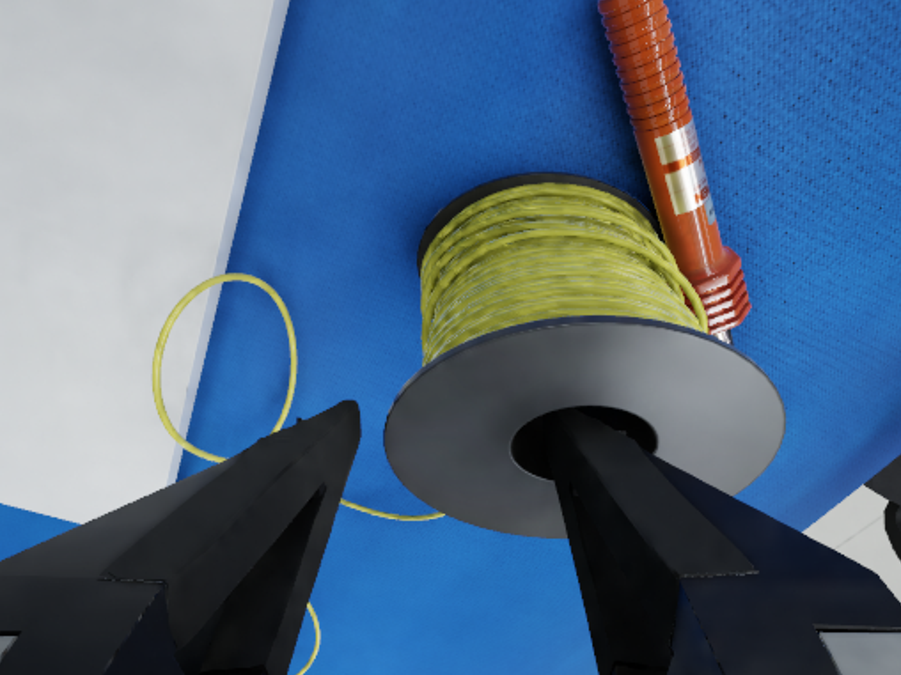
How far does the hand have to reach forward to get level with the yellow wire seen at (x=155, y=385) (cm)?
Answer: 3.8 centimeters.
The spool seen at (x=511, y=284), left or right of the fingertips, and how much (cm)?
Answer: Right: 1.5 centimeters.
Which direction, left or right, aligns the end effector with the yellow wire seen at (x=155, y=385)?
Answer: Left.
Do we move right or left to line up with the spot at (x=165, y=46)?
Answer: Left.
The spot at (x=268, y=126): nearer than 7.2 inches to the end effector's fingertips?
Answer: Yes.
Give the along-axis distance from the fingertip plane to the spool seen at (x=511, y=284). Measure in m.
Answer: 0.021 meters.
